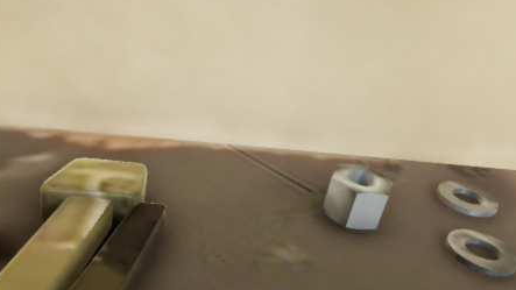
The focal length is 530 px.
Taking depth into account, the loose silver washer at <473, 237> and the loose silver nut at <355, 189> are 0.048 m apart.
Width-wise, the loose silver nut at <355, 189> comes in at 0.019 m.
